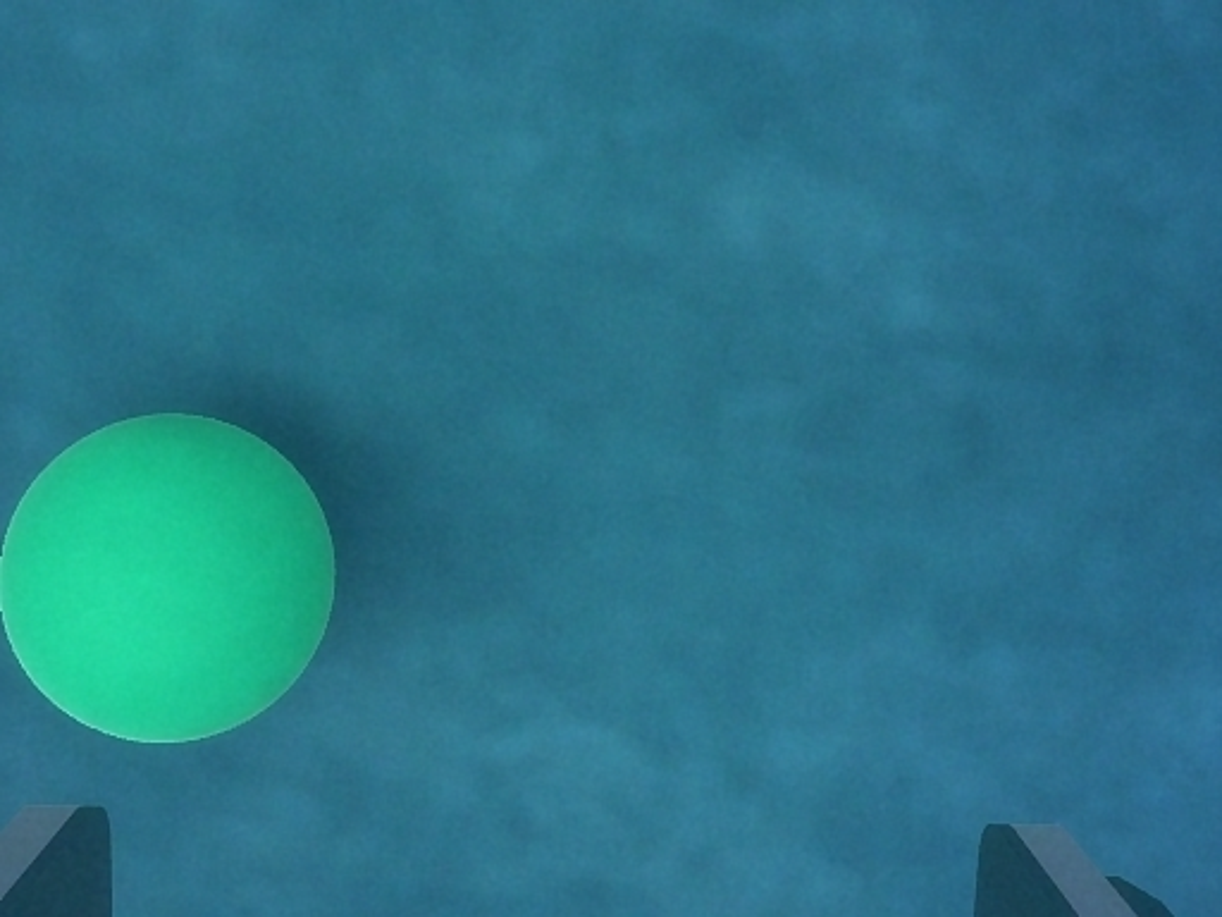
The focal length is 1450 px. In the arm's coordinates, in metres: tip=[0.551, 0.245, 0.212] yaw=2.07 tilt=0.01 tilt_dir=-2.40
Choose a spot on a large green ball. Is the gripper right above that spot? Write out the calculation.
Large green ball: at (103, 581)
Where the gripper would land: (558, 542)
Offset right in the picture ≈ -0.079 m
Offset up in the picture ≈ 0.004 m
Picture right, in the arm's axes = (cos(yaw), sin(yaw)) = (cos(2.07), sin(2.07)) = (-0.479, 0.878)
Picture up, in the arm's axes = (-sin(yaw), cos(yaw)) = (-0.878, -0.479)
Move = offset right × picture right + offset up × picture up = -0.079 × (-0.479, 0.878) + 0.004 × (-0.878, -0.479) = (0.034, -0.071) m
Goal = tip + move = (0.551, 0.245) + (0.034, -0.071) = (0.585, 0.174) m
Distance to move = √(0.034² + (-0.071)²) = 0.079 m
Lined up (within 0.02 m)? 0.079 ≥ 0.02, so no
